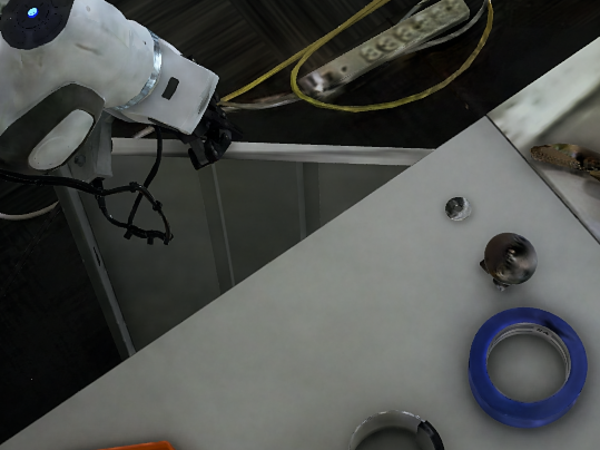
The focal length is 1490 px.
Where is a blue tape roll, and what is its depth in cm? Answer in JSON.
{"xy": [544, 412], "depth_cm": 136.5}
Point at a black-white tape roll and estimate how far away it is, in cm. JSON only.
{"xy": [410, 421], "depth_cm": 135.0}
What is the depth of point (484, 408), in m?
1.384
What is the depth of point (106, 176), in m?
1.435
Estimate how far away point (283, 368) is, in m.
1.408
